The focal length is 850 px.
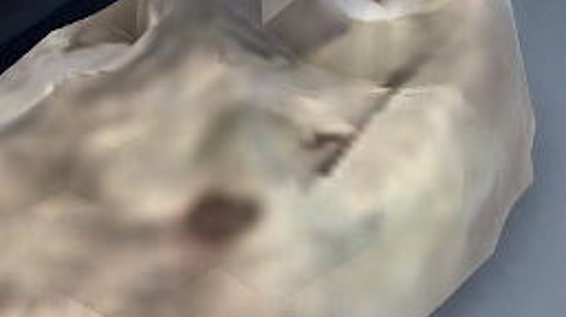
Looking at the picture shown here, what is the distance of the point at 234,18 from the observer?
0.615ft

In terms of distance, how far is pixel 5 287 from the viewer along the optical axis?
15.4cm

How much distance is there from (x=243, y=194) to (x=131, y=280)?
0.087ft

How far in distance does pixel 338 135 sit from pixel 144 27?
5.8 centimetres

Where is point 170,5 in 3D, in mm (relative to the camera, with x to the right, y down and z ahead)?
(-25, -34, 189)

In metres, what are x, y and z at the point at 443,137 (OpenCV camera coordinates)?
(0.033, -0.004, 0.176)

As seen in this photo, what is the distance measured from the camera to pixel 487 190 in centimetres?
19.7

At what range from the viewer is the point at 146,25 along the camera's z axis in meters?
0.199

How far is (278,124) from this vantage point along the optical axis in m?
0.168

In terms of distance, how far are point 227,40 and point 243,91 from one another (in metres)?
0.016

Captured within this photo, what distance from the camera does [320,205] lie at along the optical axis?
6.58 inches

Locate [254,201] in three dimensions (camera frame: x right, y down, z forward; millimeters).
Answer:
(-6, 8, 164)

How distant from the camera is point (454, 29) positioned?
0.193 metres

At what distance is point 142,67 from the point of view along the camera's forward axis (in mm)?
180

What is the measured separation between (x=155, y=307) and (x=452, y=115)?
7.1 centimetres

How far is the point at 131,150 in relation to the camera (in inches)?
6.49

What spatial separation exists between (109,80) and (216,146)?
0.029 meters
